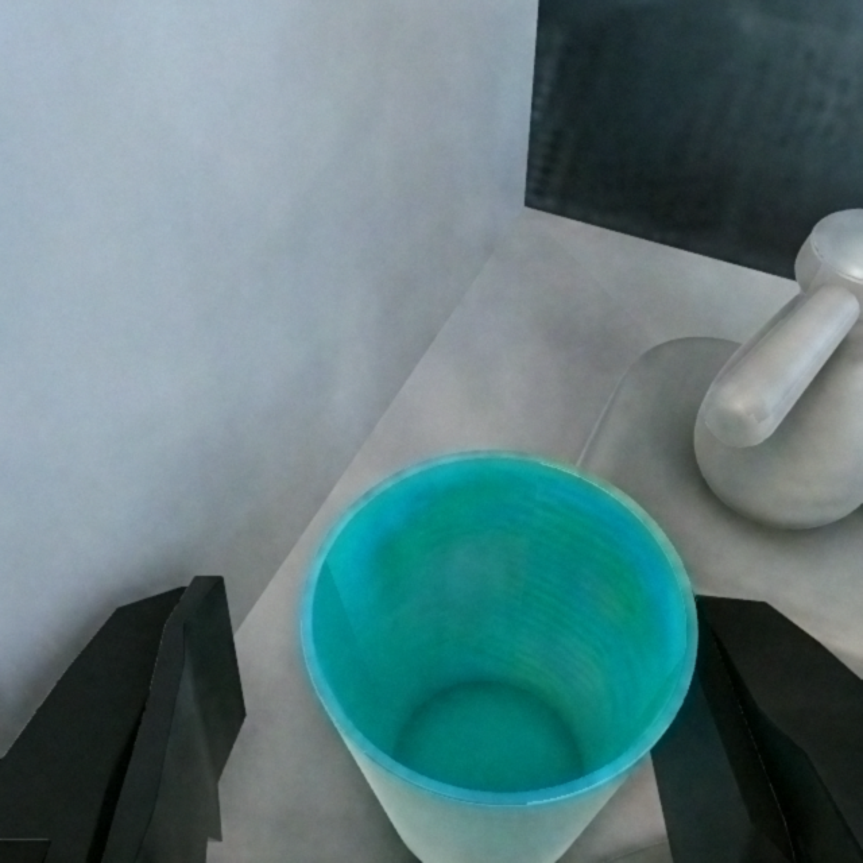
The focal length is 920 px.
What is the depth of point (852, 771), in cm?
7.3
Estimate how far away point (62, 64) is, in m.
0.079
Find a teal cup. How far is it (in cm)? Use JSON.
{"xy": [530, 579], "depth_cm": 12.1}
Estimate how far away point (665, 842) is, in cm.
12.6
